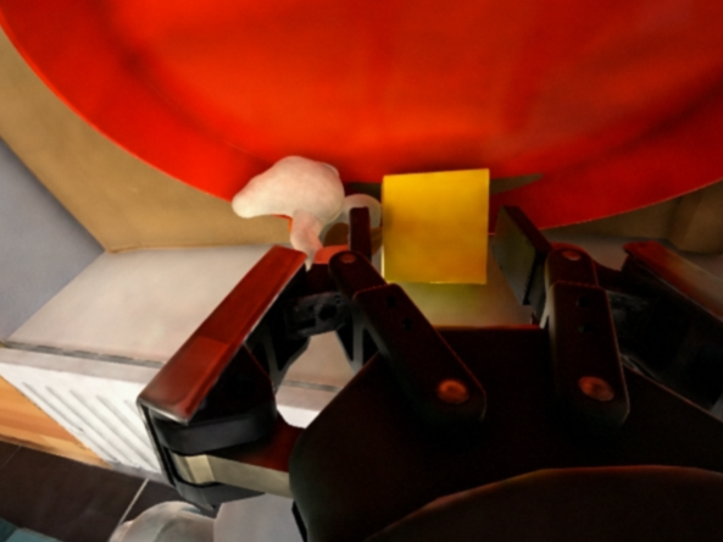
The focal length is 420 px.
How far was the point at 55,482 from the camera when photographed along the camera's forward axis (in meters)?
0.289

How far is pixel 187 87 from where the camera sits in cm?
13.1

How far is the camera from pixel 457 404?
74 millimetres

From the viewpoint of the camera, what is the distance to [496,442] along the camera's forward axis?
0.074 metres

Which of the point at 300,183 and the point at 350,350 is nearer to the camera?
the point at 350,350

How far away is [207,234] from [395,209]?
0.428 feet

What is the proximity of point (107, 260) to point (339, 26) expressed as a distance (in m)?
0.232

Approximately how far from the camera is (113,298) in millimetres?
231

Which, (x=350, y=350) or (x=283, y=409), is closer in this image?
(x=350, y=350)

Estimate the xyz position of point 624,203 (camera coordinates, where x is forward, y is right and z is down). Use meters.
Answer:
(0.151, 0.093, -0.024)

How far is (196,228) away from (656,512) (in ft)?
0.793

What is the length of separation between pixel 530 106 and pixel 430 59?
37 mm

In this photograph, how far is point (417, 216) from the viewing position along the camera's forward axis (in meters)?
0.160

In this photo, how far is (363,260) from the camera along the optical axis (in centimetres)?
12.3

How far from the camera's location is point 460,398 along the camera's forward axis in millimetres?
74

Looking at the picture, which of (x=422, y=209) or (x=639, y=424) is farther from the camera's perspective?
(x=422, y=209)

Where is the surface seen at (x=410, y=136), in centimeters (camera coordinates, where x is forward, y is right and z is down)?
(14.9, 1.7, -4.7)
